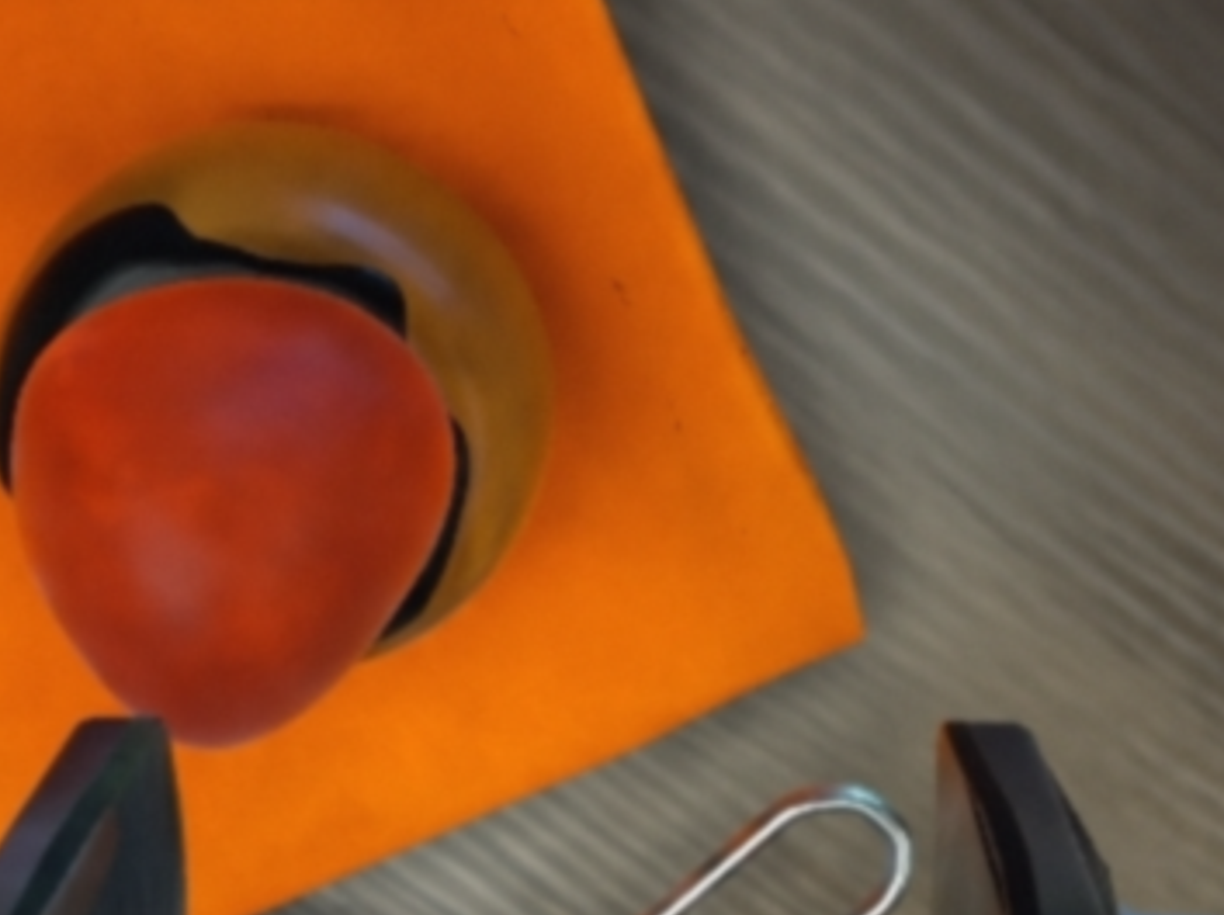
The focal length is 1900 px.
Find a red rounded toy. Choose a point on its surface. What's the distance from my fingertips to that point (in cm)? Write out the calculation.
Where the fingertips would meet: at (558, 806), depth ≈ 15.6 cm
Red rounded toy: at (171, 528), depth ≈ 16.5 cm
Forward = object depth - fingertip depth = 16.5 - 15.6 = 0.9 cm
Right of the fingertips ≈ -3.4 cm
Down from the fingertips ≈ -2.4 cm
Straight-line distance = √(forward² + right² + down²) = √(0.9² + (-3.4)² + (-2.4)²) = 4.3 cm
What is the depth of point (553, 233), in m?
0.214
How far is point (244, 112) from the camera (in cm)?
21.2
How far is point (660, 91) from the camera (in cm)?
22.4
